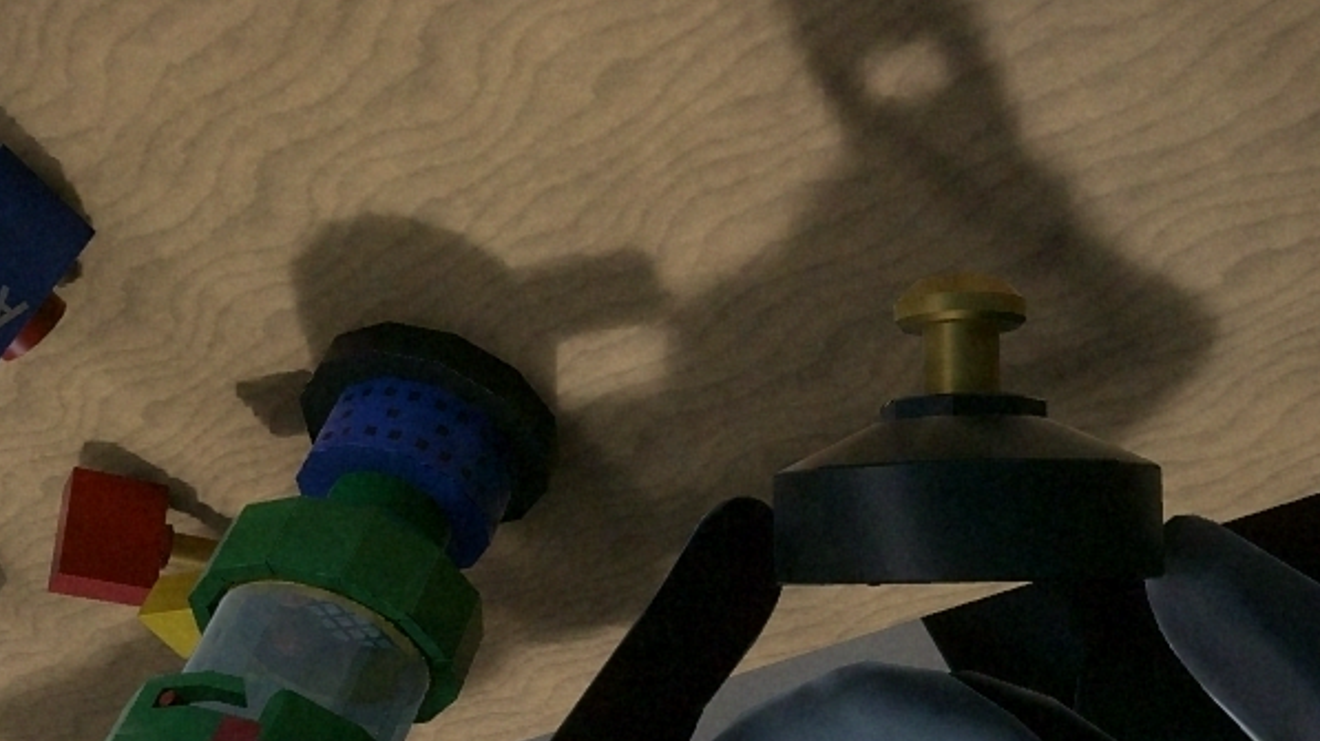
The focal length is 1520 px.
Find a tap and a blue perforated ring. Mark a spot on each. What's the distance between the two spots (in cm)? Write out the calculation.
Tap: pixel (89, 562), depth ≈ 42.1 cm
Blue perforated ring: pixel (410, 447), depth ≈ 35.8 cm
Difference across the image ≈ 10.9 cm
Depth difference = 42.1 − 35.8 = 6.3 cm
Total distance = √(difference across the image² + depth difference²) = √(10.9² + 6.3²) = 12.6 cm
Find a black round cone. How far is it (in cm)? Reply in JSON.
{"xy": [980, 503], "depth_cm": 12.1}
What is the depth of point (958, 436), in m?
0.13
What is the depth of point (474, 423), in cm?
37.1
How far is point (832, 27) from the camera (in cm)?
28.7
